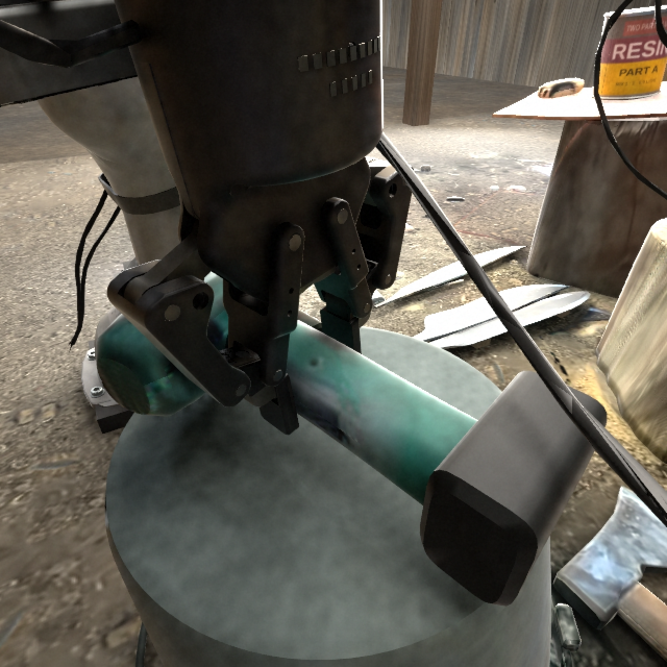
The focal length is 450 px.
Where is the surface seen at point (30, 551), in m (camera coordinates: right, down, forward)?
(-0.271, 0.195, 0.402)

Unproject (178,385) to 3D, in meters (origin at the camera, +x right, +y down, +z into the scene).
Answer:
(-0.073, 0.024, 0.212)

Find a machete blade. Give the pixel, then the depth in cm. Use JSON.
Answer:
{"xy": [459, 270], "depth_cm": 83.5}

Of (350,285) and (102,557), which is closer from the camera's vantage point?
(350,285)

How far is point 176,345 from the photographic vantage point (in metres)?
0.141

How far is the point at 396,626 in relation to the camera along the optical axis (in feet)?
0.564

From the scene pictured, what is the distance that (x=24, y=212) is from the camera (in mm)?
1131

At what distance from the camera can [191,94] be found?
4.56 inches

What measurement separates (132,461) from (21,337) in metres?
0.583

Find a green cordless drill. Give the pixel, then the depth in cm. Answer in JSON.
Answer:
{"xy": [503, 515], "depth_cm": 13.4}

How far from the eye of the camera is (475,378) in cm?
28.8

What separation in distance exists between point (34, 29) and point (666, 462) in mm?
591

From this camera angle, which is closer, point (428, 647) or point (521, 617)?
point (428, 647)

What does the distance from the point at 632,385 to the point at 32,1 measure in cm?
60.4

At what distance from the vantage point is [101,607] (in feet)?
1.190

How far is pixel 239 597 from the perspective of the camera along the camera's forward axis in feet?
0.591

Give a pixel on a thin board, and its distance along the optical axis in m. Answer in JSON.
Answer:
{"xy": [584, 104], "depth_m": 0.728}

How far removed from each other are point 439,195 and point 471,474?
119.6cm

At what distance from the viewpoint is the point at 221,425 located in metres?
0.255

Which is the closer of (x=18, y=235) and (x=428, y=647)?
(x=428, y=647)
